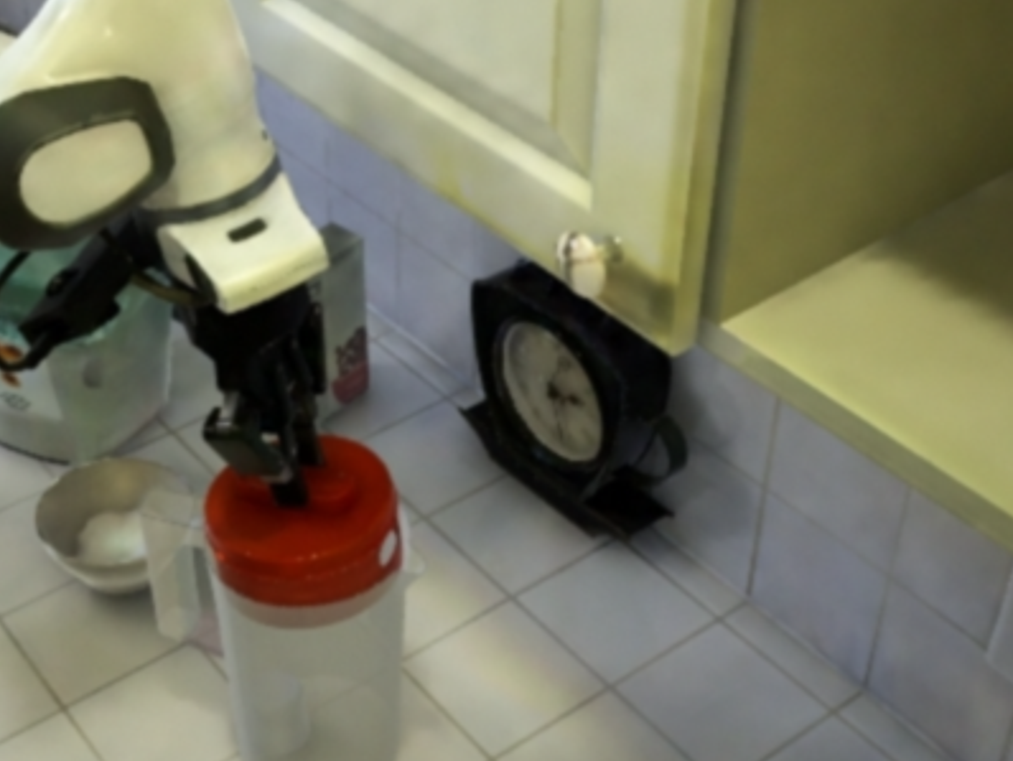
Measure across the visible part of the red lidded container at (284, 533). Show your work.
Actual size ~ 11.9 cm
Edges: (214, 557), (396, 496)
Size in the image = sqrt((396 - 214)**2 + (557 - 496)**2) = 192 px
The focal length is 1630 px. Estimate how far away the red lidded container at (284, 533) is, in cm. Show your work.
Distance = focal length * actual size / size in the image = 1630 * 11.9 / 192 = 101.0 cm
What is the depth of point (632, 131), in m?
0.695
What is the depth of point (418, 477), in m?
1.388
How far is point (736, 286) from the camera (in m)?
0.722
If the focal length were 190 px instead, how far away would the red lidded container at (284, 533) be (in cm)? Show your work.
Distance = focal length * actual size / size in the image = 190 * 11.9 / 192 = 11.8 cm
